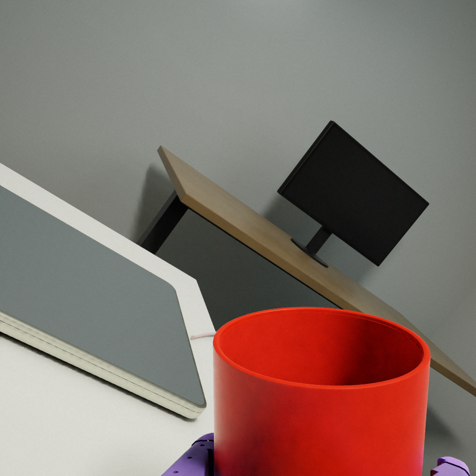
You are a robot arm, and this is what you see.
State whether the laptop at (132, 332) appears left or right of the gripper. left
What's the remaining forward stroke to the laptop at (132, 332) in cm? 19.8
